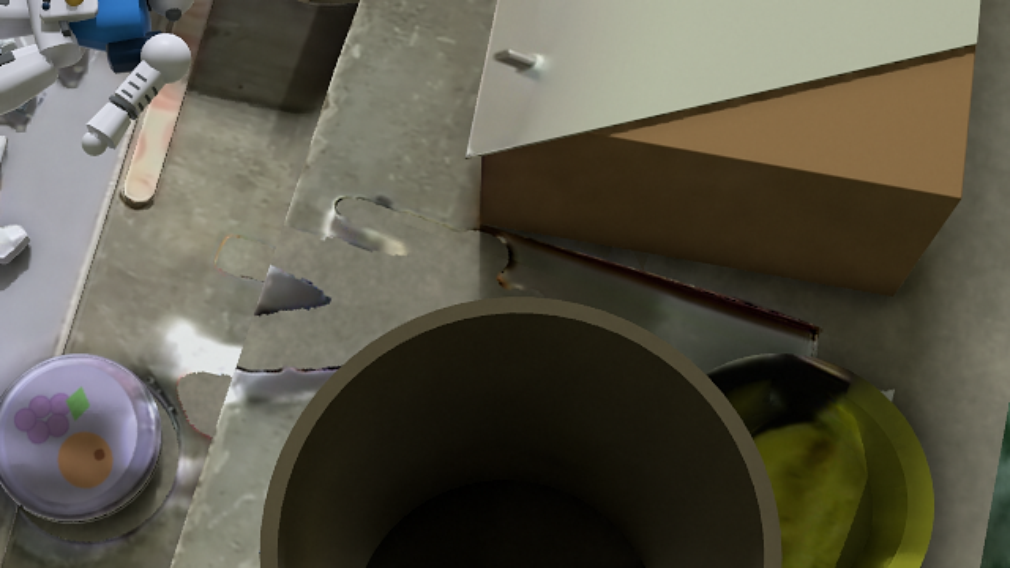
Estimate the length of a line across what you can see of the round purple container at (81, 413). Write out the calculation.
Actual span ≈ 6.9 cm
Opposite edges: (81, 353), (81, 523)
Span in pixels = 523 - 353 = 170 px
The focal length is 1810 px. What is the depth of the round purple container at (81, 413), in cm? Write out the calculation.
Depth = focal length · actual span / span in pixels = 1810 · 6.9 / 170 = 73.5 cm
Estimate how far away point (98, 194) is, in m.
0.767
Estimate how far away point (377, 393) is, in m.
0.554
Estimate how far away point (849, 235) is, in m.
0.677
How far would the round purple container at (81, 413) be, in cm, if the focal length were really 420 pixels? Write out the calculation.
Depth = focal length · actual span / span in pixels = 420 · 6.9 / 170 = 17.0 cm
